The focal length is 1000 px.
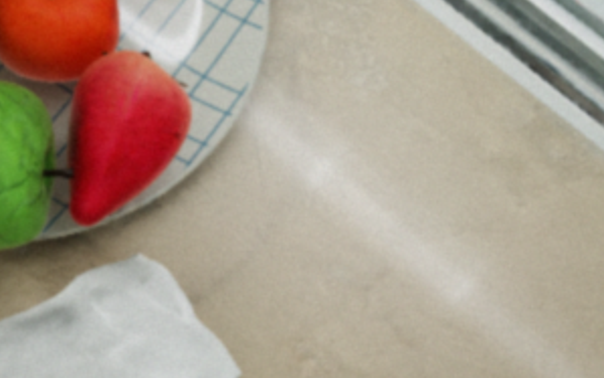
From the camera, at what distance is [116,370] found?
35.5 centimetres

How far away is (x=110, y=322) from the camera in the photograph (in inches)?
14.13

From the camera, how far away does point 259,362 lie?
0.448 metres

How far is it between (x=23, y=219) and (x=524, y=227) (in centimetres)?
24.2

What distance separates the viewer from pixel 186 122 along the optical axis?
1.386ft

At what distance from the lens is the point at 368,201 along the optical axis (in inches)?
19.04

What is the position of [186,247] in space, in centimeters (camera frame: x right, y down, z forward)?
(-5.3, 2.7, 45.7)

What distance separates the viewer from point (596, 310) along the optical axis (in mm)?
491

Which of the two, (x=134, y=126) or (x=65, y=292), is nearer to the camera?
(x=65, y=292)

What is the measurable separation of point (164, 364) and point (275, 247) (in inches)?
4.73

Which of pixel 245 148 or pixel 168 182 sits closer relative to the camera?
pixel 168 182

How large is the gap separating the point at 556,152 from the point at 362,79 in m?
0.104

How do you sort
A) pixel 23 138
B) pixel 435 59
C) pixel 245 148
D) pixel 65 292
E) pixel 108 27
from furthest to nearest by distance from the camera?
pixel 435 59 > pixel 245 148 > pixel 108 27 > pixel 23 138 > pixel 65 292

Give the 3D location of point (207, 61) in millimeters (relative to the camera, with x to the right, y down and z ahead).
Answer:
(-46, -62, 480)

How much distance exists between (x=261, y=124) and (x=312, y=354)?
0.112 metres

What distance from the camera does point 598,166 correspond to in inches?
20.35

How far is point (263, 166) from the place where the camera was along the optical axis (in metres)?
0.478

